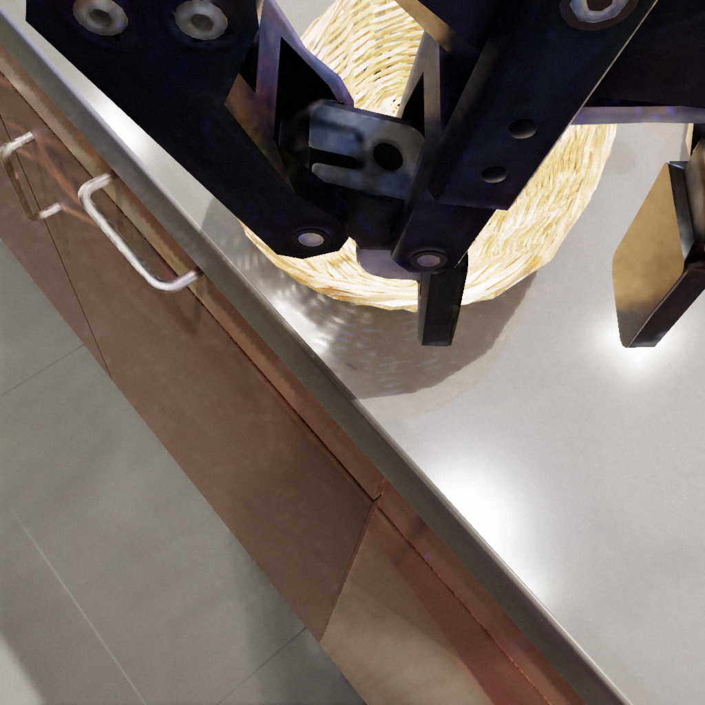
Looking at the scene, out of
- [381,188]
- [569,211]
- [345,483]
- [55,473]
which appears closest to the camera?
[381,188]

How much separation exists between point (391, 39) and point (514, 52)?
37.3 cm

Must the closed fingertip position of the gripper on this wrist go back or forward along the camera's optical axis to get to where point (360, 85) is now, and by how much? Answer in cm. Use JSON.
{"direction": "forward", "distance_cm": 24.8}

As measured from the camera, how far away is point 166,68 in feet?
0.279

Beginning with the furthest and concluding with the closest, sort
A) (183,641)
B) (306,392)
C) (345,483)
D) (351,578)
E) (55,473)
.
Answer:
(55,473)
(183,641)
(351,578)
(345,483)
(306,392)

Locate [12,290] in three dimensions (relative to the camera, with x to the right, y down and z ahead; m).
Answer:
(-0.604, -0.109, 1.394)

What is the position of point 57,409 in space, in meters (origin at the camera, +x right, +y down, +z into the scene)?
(-0.488, 0.094, 1.301)

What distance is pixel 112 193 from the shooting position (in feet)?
1.860

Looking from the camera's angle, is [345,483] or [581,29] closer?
[581,29]

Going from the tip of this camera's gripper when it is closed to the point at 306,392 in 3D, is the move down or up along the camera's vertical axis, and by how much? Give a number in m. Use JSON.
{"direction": "down", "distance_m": 0.034}

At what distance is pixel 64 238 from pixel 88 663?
2.109ft

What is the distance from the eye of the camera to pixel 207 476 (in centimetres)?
101.2

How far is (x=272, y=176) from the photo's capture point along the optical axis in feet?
0.343

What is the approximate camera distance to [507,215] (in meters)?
0.394

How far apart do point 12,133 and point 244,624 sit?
0.768 meters

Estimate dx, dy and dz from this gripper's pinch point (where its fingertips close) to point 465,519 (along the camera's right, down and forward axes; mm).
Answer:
(9, 81, 164)

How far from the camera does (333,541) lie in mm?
648

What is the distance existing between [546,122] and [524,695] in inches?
18.11

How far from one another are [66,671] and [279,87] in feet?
3.891

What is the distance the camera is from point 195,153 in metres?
0.100

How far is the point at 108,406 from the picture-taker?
1311 millimetres

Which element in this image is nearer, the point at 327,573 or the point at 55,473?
the point at 327,573

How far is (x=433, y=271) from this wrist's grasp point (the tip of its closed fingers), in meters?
0.050

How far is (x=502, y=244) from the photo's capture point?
0.375 m

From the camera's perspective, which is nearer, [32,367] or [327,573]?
[327,573]

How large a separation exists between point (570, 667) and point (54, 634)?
3.305ft

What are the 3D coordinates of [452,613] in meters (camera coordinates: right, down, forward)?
(0.063, 0.165, 0.496)
